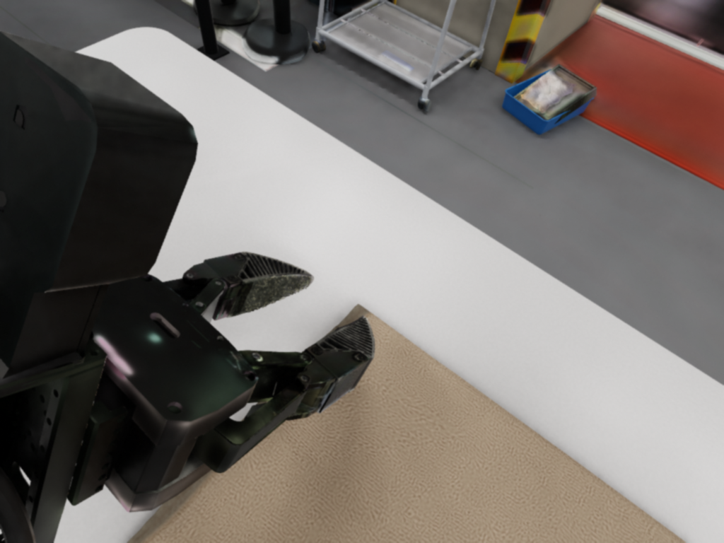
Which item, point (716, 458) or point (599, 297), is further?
point (599, 297)

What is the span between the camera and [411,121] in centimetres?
178.4

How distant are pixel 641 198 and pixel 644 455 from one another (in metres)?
1.555

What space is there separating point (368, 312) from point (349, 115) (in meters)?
1.535

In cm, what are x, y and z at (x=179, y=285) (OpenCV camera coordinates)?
(-9.6, 0.7, 25.5)

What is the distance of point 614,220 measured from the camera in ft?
5.166

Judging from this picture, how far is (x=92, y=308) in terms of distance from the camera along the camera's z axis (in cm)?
13.1

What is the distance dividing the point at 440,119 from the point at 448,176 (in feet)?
0.993

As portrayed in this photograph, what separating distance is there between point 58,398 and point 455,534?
0.764 ft

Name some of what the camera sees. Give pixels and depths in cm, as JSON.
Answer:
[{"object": "crumpled whitish package", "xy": [540, 92], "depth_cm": 179.6}, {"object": "post", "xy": [276, 34], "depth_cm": 196.5}, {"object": "rack", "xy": [384, 25], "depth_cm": 200.3}]

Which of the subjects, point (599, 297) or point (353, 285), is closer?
point (353, 285)

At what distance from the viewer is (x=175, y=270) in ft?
1.290

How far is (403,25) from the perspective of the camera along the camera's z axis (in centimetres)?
201.5

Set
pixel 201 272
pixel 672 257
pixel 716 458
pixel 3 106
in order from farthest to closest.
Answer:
pixel 672 257, pixel 716 458, pixel 201 272, pixel 3 106

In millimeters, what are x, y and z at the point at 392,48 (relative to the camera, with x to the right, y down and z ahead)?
(121, -875, 1907)

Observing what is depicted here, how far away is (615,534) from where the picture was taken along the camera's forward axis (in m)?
0.290

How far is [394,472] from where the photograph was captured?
0.300 meters

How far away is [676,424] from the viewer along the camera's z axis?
1.157ft
